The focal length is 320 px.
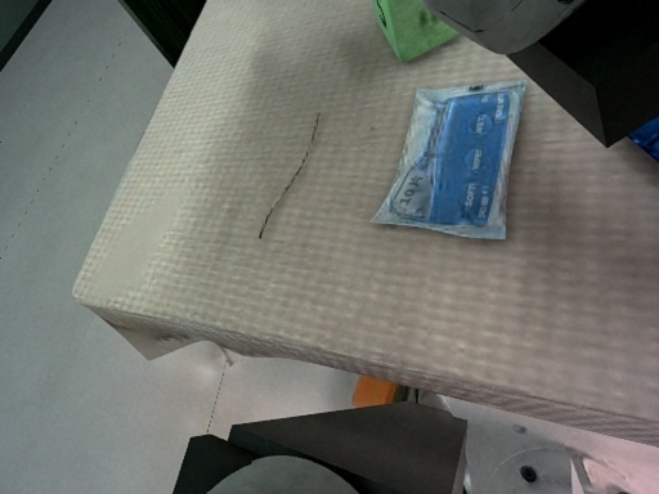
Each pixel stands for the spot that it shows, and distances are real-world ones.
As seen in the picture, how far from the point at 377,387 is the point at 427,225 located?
0.69 meters

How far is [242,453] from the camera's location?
20.1 centimetres

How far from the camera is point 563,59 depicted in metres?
0.06

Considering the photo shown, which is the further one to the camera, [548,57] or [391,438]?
[391,438]

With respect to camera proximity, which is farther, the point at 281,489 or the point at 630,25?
the point at 281,489

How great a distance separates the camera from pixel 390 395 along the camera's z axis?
783 mm

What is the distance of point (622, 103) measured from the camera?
2.39 inches

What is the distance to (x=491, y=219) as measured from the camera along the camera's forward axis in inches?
7.79

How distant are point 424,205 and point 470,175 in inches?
1.32

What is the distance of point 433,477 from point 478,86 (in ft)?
0.91

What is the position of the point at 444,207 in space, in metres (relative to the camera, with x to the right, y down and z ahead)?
(0.075, -0.025, 0.209)

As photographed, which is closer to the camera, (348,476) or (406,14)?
(348,476)

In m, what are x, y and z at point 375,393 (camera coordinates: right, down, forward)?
(0.113, 0.363, 0.799)

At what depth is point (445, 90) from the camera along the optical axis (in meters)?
0.25

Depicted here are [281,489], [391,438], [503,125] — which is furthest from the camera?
[391,438]

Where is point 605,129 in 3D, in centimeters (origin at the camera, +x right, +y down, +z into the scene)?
(5.7, -2.4, 6.6)

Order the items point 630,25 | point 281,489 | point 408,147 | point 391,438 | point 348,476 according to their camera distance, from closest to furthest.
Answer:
point 630,25 → point 281,489 → point 348,476 → point 408,147 → point 391,438

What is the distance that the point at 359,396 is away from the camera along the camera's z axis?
80.9cm

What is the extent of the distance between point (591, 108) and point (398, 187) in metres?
0.16

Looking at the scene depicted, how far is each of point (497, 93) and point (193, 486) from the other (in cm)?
33.0

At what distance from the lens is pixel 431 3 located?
0.212ft

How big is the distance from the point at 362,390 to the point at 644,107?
84.5cm

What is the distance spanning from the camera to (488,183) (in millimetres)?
200
